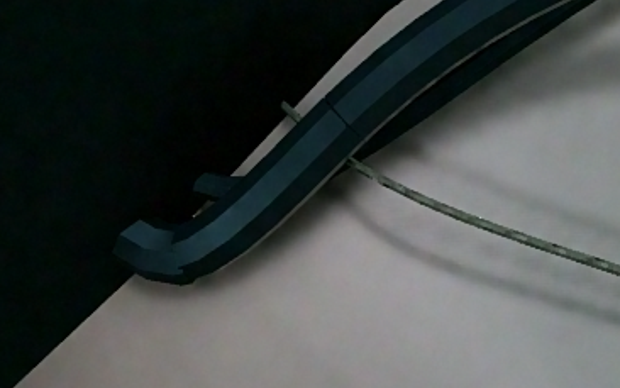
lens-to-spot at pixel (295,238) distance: 149 mm
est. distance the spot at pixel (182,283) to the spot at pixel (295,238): 21 mm
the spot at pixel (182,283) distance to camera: 147 mm
